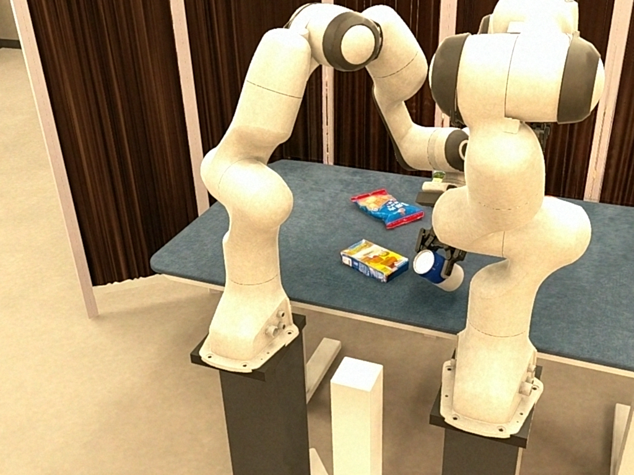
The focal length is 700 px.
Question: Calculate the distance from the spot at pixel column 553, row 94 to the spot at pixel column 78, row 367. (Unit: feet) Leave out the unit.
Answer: 7.1

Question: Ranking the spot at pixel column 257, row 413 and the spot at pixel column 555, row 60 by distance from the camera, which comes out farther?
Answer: spot at pixel column 257, row 413

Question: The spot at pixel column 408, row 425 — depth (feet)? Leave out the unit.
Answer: 7.4

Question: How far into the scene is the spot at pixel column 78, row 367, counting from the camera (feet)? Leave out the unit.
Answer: 8.4

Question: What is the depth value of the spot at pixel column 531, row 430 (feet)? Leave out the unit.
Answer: 7.3

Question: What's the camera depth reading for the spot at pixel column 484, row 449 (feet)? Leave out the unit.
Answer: 4.4

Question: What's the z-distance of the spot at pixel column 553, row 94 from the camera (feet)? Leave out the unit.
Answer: 2.8

